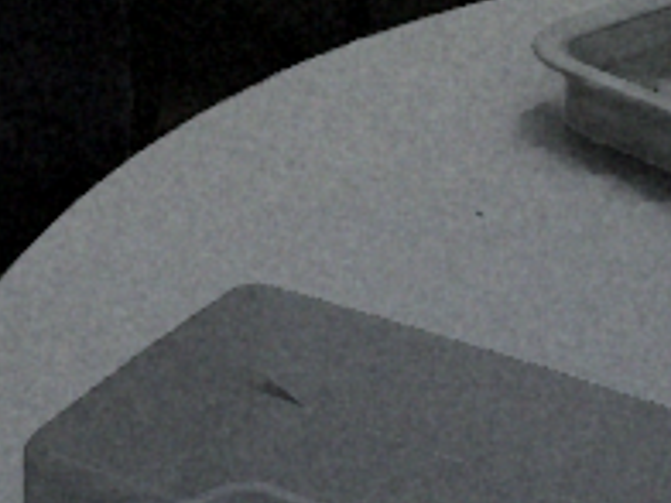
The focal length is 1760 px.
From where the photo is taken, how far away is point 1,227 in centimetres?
186.6

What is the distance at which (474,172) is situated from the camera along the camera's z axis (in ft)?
1.93

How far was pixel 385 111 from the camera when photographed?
24.91 inches

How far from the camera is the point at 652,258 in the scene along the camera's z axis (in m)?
0.54

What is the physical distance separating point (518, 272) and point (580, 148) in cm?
9.5

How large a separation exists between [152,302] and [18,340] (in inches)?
1.64

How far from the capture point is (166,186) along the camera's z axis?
57.2 centimetres

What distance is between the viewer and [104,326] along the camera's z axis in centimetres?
49.2

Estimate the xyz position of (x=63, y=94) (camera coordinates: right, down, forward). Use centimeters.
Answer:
(-22.4, -13.0, 145.6)

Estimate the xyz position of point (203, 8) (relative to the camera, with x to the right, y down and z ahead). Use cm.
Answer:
(-18.0, -33.1, 241.5)

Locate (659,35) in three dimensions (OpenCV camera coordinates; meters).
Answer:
(0.119, -0.079, 0.655)

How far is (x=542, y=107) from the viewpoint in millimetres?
640

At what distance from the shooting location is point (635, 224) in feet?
1.83

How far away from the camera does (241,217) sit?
1.819ft

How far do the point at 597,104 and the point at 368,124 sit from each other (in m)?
0.08
